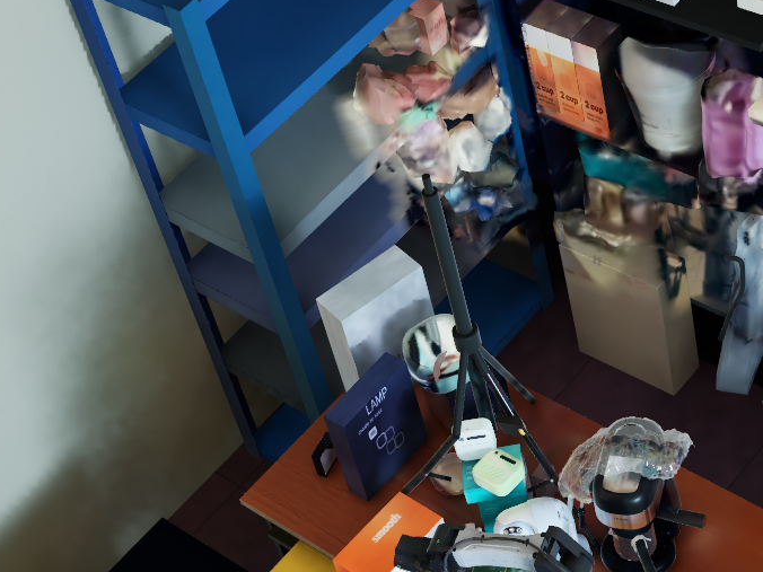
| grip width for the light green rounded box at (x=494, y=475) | 0.1 metres |
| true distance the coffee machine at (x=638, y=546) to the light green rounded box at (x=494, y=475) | 0.3 metres |
